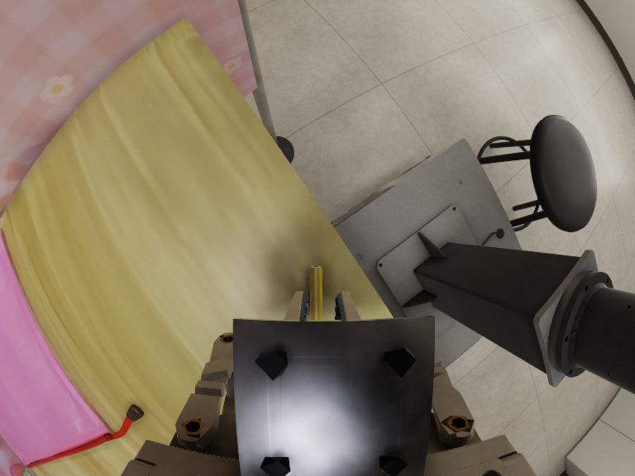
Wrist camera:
Let me know the depth of the yellow pencil near (317, 270). In cm, please. 16.8cm, roughly.
please estimate depth for pixel (100, 289)
In cm, please. Around 16.4cm.
Where along the depth axis is pixel (239, 283), counting from the camera? In cm, please. Depth: 17.2cm.
Say the depth of pixel (249, 155). In cm, please. 16.8cm.
